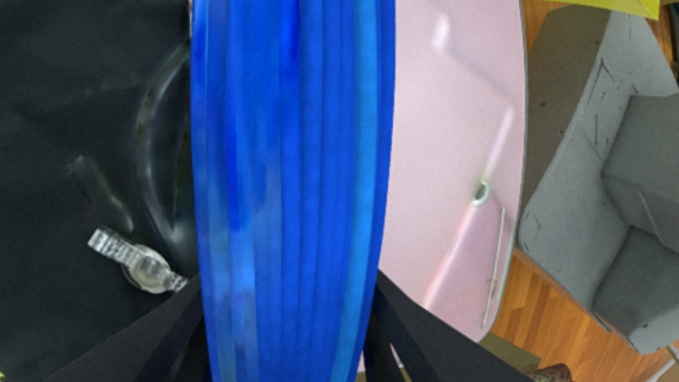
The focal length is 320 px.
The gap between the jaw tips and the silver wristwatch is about 11.0 centimeters.
